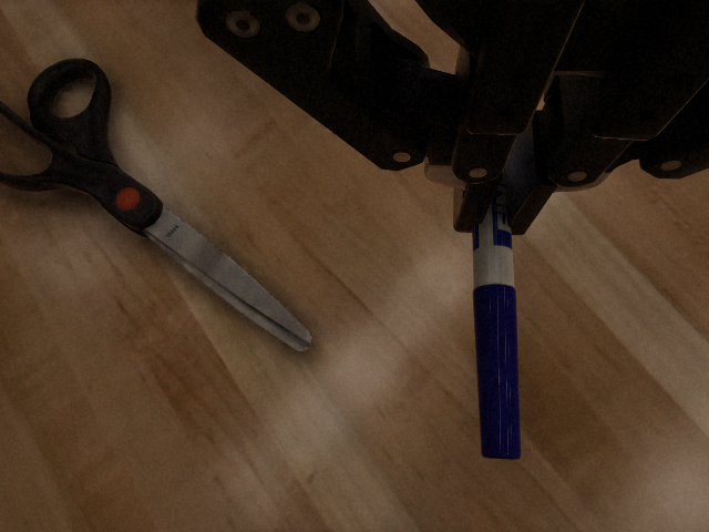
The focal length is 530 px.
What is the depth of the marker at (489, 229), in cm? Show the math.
Actual span ~ 1.1 cm
Opposite edges: (472, 230), (510, 228)
Apparent span = sqrt((510 - 472)**2 + (230 - 228)**2) = 38 px
Distance = focal length * actual span / apparent span = 530 * 1.1 / 38 = 15.3 cm
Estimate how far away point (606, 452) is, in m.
0.194
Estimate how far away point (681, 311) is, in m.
0.209
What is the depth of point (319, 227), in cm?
22.9
